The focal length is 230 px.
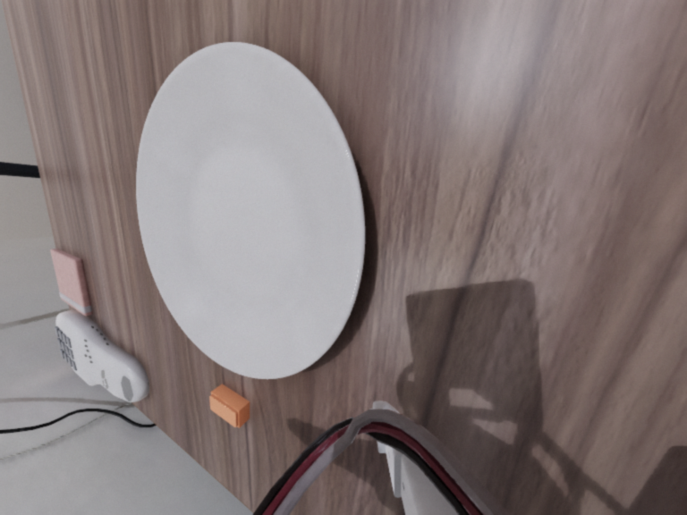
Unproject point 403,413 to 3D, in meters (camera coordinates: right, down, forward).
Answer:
(0.030, 0.078, 0.117)

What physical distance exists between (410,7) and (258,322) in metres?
0.162

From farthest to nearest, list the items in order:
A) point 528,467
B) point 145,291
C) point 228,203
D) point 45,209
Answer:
point 45,209 → point 145,291 → point 228,203 → point 528,467

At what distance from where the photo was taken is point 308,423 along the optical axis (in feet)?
0.494

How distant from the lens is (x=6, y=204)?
1.018 metres

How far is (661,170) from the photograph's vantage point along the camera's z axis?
6.5cm

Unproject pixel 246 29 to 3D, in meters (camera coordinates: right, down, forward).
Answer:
(-0.050, -0.117, 0.120)

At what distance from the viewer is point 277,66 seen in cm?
9.3

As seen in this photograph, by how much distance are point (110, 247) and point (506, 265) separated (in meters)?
0.343

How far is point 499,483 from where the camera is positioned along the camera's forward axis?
0.331 ft

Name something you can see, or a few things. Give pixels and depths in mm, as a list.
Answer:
- remote control [88,358]: 280 mm
- orange block [230,401]: 175 mm
- notebook [70,279]: 298 mm
- white plate [250,272]: 141 mm

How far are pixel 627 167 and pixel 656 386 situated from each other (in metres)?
0.069

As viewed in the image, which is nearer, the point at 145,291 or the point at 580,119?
the point at 580,119

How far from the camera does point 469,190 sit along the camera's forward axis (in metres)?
0.087

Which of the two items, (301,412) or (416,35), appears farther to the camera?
(301,412)

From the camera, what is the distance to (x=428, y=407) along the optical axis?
4.33 inches

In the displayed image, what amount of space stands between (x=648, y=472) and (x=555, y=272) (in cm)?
7.3

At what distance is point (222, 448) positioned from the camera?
209mm
